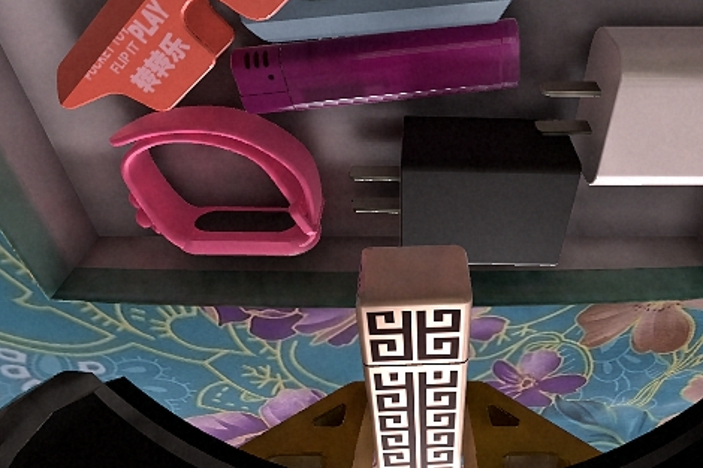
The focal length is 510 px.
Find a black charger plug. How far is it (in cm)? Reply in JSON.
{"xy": [471, 207], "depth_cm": 15.0}
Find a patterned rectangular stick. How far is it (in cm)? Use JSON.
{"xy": [419, 426], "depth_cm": 9.9}
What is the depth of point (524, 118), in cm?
16.2
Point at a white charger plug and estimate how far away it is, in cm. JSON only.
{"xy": [691, 130], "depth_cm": 13.7}
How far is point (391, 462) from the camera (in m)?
0.11
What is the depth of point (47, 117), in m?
0.16
